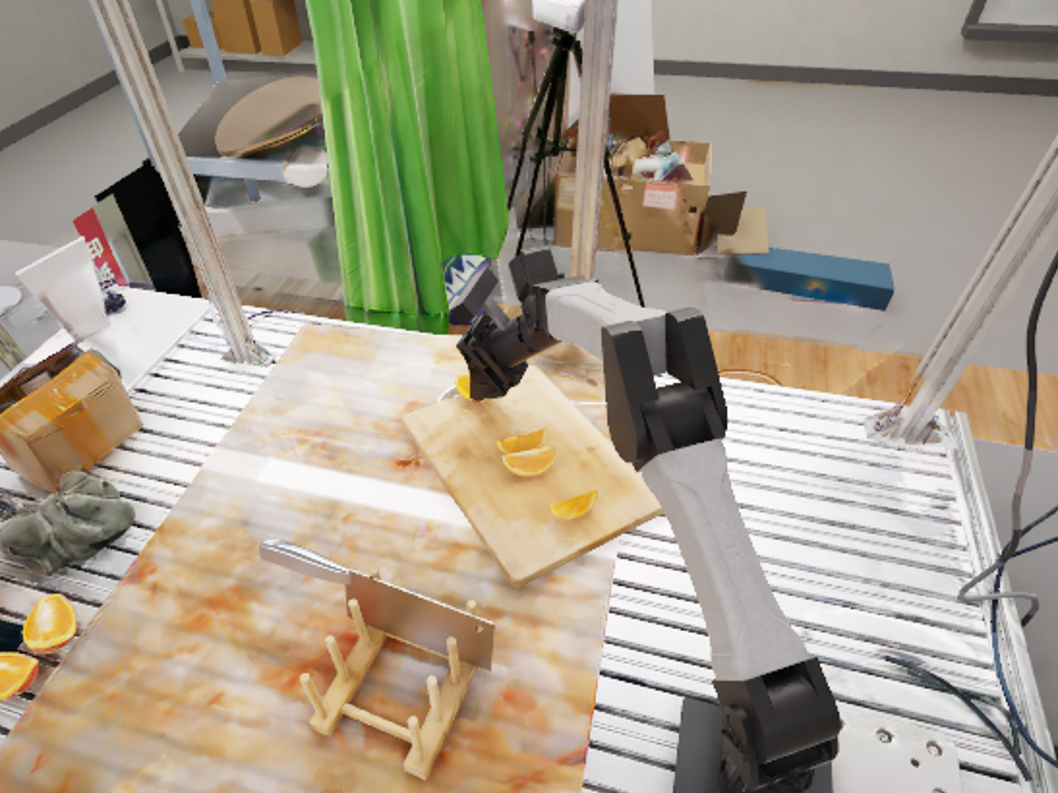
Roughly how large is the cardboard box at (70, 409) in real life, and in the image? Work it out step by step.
Physical size: about 19.8 cm
Edges: (4, 458), (121, 373)
Size in the image = sqrt((121 - 4)^2 + (458 - 373)^2) = 145 px
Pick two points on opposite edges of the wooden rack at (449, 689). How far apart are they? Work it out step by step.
Physical size: about 13.8 cm
Edges: (333, 660), (454, 715)
Size in the image = sqrt((454 - 333)^2 + (715 - 660)^2) = 133 px
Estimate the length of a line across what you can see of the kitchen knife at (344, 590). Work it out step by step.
Physical size: about 28.6 cm
Edges: (259, 556), (493, 649)
Size in the image = sqrt((493 - 259)^2 + (649 - 556)^2) = 252 px
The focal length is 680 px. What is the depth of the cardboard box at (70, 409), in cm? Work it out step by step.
Distance from the camera = focal length * physical size / size in the image = 680 * 19.8 / 145 = 92.9 cm
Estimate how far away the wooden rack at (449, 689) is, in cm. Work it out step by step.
Distance from the camera = focal length * physical size / size in the image = 680 * 13.8 / 133 = 70.6 cm
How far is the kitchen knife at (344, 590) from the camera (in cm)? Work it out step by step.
Distance from the camera = focal length * physical size / size in the image = 680 * 28.6 / 252 = 77.2 cm
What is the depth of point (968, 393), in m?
2.106
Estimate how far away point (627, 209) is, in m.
2.639
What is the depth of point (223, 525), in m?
0.921
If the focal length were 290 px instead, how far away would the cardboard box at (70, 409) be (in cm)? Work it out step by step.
Distance from the camera = focal length * physical size / size in the image = 290 * 19.8 / 145 = 39.6 cm
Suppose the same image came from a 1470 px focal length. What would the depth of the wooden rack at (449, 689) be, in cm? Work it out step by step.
Distance from the camera = focal length * physical size / size in the image = 1470 * 13.8 / 133 = 152.5 cm
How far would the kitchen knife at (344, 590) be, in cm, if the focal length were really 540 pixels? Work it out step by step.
Distance from the camera = focal length * physical size / size in the image = 540 * 28.6 / 252 = 61.3 cm
